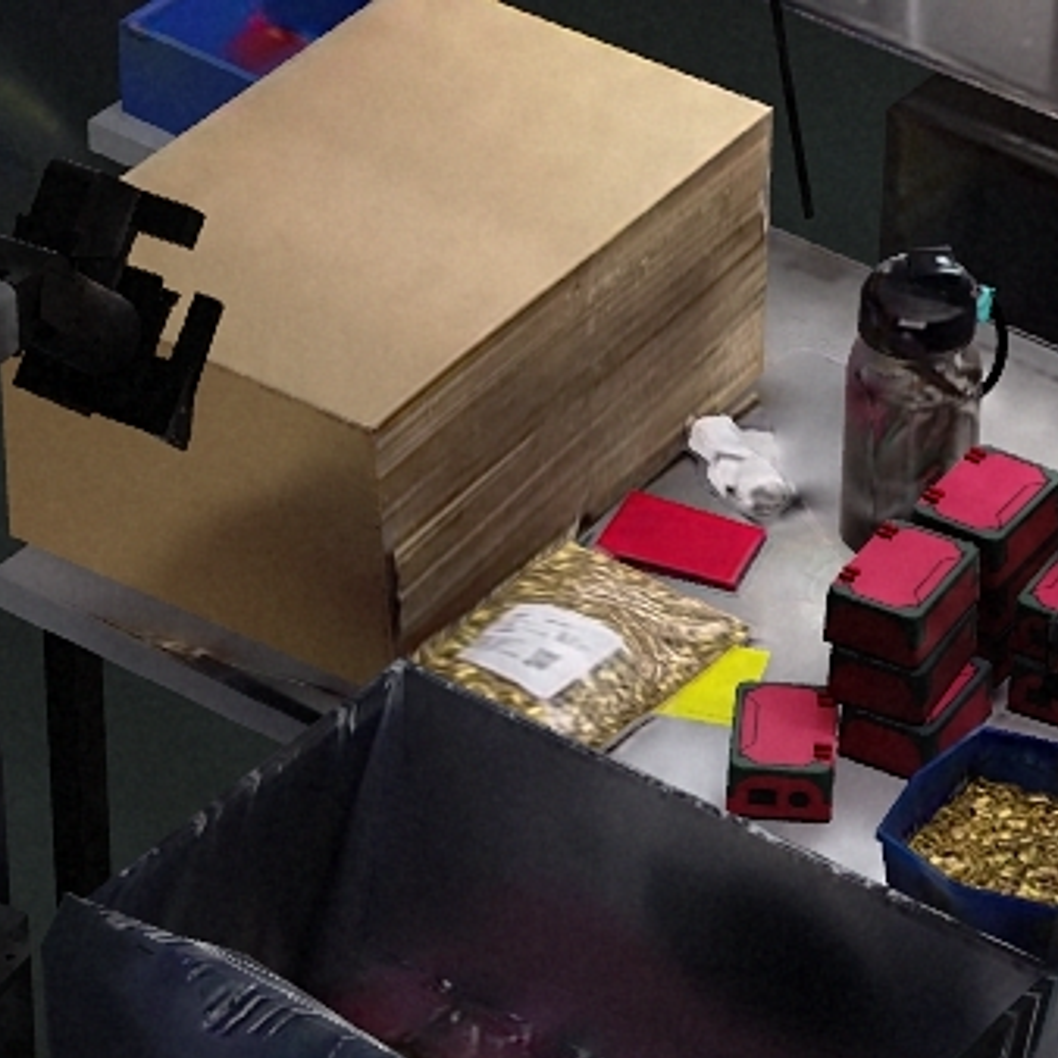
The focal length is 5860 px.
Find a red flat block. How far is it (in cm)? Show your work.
Pixel: (712, 536)
Opposite edges: (610, 522), (751, 564)
Size in the image = √((751 - 610)² + (564 - 522)²) = 147 px
Real size ≈ 11.2 cm
Depth = focal length · real size / size in the image = 5860 · 11.2 / 147 = 446.5 cm
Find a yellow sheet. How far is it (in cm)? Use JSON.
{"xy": [708, 705], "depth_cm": 412.9}
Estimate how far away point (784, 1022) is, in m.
3.945
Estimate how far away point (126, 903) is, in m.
3.827
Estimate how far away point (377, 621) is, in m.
4.086
